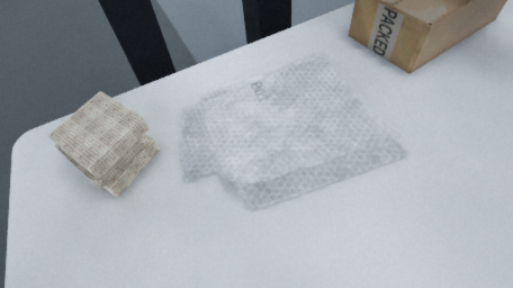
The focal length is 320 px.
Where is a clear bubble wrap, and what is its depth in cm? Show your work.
Position in the image: (261, 116)
Edges: (180, 158), (357, 97)
Size in the image = sqrt((357 - 180)**2 + (158 - 97)**2) = 187 px
Physical size ~ 30.5 cm
Distance = focal length * physical size / size in the image = 320 * 30.5 / 187 = 52.2 cm
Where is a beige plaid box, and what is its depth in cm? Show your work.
Position in the image: (105, 120)
Edges: (72, 158), (124, 105)
Size in the image = sqrt((124 - 72)**2 + (158 - 105)**2) = 74 px
Physical size ~ 10.3 cm
Distance = focal length * physical size / size in the image = 320 * 10.3 / 74 = 44.5 cm
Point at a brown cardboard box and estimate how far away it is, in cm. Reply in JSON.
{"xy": [410, 21], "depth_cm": 50.1}
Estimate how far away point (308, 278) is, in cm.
38.5
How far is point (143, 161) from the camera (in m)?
0.509
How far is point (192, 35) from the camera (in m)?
2.004
